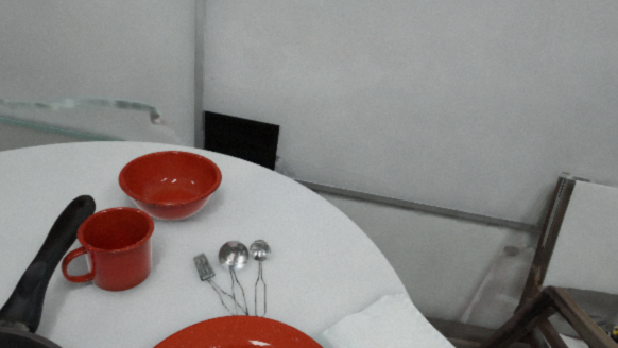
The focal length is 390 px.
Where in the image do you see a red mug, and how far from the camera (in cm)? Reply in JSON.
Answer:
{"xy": [114, 232], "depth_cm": 57.3}

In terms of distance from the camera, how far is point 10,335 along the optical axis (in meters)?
0.41

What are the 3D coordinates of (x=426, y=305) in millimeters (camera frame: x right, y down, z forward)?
(413, 461, 1371)

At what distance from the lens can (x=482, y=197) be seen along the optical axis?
111.4cm

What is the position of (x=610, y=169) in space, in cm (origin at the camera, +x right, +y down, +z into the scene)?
(79.7, -1.3, 102.9)

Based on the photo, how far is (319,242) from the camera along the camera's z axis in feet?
2.25

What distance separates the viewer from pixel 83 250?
1.650 ft

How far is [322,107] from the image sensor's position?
3.360 ft

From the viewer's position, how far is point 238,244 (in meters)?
0.61

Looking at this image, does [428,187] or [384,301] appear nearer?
[384,301]

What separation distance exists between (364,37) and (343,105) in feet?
0.57

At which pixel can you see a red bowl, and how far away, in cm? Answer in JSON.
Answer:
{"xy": [182, 197], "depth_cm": 72.1}

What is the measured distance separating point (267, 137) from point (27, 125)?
69.2cm

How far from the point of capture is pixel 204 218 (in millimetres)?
693

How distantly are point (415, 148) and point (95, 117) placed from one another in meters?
0.90

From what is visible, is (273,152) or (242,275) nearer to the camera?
(242,275)

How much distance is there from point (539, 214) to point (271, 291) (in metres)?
0.91

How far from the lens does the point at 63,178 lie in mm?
721

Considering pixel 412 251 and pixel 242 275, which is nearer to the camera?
pixel 242 275

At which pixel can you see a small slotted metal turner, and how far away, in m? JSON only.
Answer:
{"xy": [208, 274], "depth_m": 0.582}
